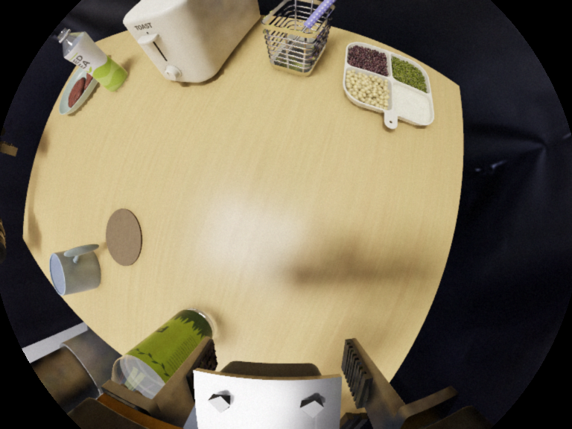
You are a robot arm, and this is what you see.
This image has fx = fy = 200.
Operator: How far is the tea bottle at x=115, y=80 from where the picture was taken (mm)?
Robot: The camera is separated from the tea bottle at x=115, y=80 by 269 mm.
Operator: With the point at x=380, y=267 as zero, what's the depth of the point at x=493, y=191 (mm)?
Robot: The depth of the point at x=493, y=191 minus the depth of the point at x=380, y=267 comes out to 236 mm.
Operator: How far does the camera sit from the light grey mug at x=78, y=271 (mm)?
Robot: The light grey mug at x=78, y=271 appears at a camera distance of 221 mm.
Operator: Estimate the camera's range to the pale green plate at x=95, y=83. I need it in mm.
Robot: The estimated depth of the pale green plate at x=95, y=83 from the camera is 286 mm.
